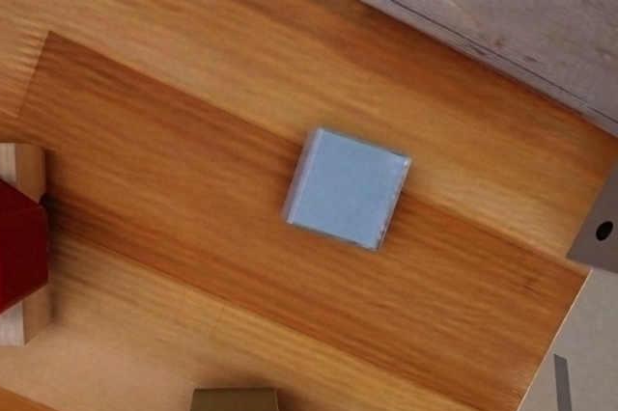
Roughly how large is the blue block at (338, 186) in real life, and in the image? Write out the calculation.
Real size ≈ 3.3 cm
Opposite edges: (294, 171), (394, 205)
Size in the image = sqrt((394 - 294)^2 + (205 - 171)^2) = 106 px
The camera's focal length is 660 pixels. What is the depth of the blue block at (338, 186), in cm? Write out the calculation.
Distance = focal length * real size / size in the image = 660 * 3.3 / 106 = 20.5 cm
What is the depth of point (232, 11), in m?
0.21
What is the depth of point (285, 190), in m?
0.22
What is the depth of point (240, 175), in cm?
22.1
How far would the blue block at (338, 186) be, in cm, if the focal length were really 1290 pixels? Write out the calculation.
Distance = focal length * real size / size in the image = 1290 * 3.3 / 106 = 40.2 cm
